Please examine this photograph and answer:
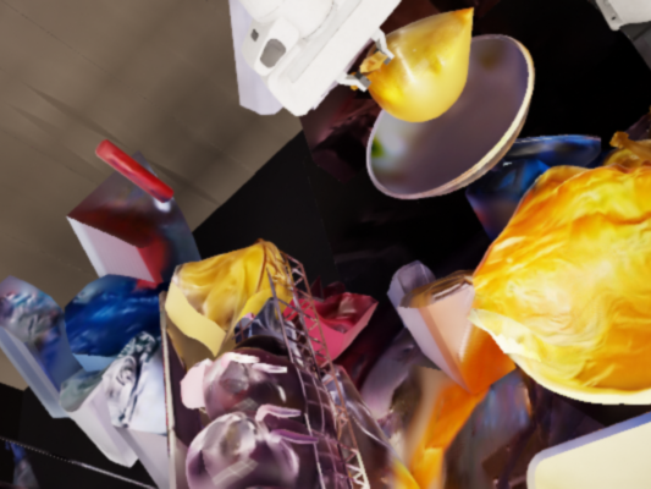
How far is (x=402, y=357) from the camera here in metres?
1.296

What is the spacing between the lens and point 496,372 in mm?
1136

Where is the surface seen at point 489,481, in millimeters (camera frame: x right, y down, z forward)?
(242, 350, 1074)

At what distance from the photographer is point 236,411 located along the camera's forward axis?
32.25 inches

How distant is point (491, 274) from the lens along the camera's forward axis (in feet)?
3.056

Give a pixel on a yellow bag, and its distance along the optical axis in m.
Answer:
(205, 291), 1.051 m

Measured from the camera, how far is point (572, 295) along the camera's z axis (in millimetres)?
893

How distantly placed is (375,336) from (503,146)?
575 millimetres

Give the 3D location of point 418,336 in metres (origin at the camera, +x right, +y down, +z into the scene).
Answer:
(0.157, 0.157, 1.229)

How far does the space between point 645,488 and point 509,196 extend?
41.4 cm

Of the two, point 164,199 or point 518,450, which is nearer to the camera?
point 518,450

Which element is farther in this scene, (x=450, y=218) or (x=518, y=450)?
(x=450, y=218)

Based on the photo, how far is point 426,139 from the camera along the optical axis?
41.87 inches

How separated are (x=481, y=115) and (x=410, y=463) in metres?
0.570

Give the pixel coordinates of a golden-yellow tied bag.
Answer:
(435,44)

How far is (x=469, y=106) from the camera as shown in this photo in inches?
40.75

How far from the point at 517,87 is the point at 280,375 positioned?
49.4cm

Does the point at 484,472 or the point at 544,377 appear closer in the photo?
the point at 544,377

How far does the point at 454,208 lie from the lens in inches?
85.34
